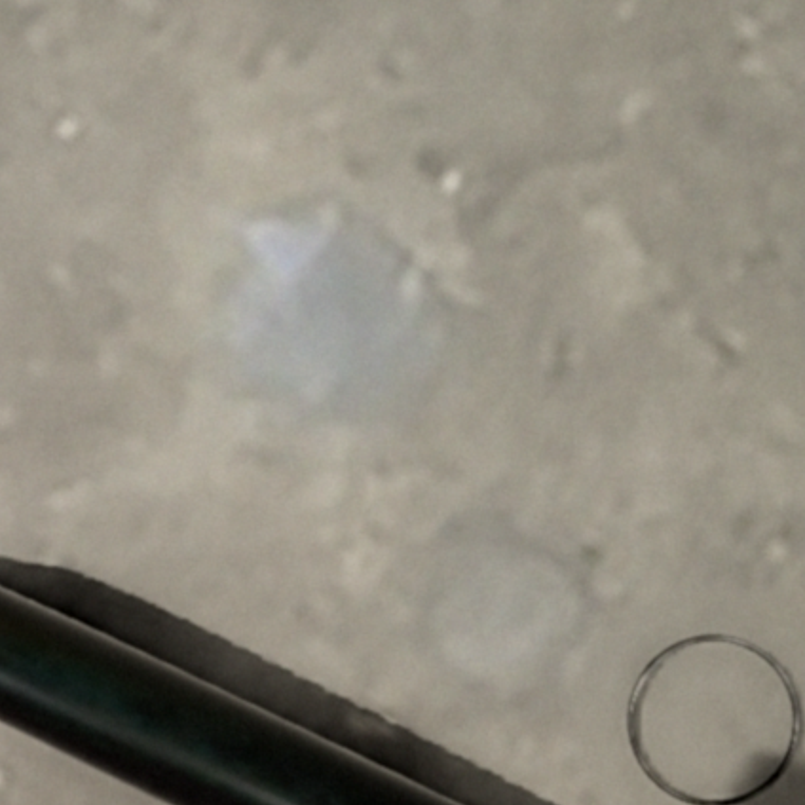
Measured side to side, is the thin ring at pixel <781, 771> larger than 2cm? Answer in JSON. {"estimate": true}
